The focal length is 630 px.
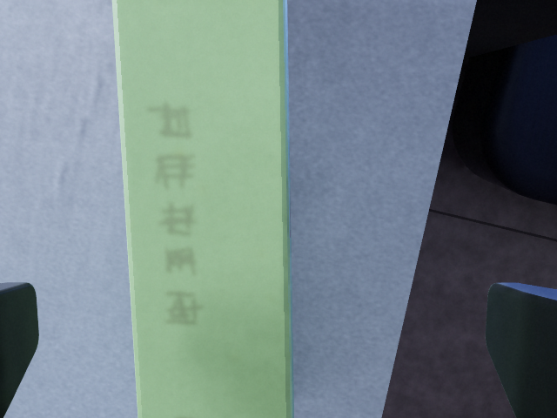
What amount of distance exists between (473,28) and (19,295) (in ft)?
2.154

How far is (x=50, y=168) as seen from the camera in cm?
27.5

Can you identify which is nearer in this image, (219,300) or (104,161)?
(219,300)

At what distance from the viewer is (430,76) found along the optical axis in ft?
0.862

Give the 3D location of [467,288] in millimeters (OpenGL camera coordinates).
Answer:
(317, -133, -1047)

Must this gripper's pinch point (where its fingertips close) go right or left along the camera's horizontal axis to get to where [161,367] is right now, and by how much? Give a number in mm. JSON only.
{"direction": "left", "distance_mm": 20}

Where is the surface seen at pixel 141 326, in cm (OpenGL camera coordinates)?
(-2.6, -2.2, -11.9)

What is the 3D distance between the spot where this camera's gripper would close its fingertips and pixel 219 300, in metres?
0.020

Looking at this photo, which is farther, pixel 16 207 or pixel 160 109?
pixel 16 207

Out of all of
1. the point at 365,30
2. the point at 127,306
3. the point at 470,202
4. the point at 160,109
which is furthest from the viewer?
the point at 470,202

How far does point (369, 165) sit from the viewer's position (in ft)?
0.886

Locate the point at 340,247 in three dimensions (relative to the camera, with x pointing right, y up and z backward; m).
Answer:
(0.027, -0.017, -0.277)

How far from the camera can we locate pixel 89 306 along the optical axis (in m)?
0.286

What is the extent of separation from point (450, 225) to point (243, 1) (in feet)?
3.175

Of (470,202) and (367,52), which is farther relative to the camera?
(470,202)

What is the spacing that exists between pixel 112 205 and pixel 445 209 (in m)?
0.825

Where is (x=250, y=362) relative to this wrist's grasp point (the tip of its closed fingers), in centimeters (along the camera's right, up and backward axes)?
(-0.3, -1.2, -2.0)

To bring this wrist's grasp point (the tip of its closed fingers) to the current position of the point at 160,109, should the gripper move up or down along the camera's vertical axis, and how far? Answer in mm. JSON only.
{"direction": "up", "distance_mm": 35}

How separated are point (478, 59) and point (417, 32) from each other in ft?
2.202

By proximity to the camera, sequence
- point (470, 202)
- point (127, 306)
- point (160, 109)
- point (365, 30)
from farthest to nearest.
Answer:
point (470, 202)
point (127, 306)
point (365, 30)
point (160, 109)

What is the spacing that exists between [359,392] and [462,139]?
67.1 cm

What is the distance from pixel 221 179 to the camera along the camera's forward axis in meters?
0.114

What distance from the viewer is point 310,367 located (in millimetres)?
287

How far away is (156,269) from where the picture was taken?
117mm

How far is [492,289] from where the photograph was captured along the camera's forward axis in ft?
0.317

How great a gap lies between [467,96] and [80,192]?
2.373ft

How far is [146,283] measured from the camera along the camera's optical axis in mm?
118
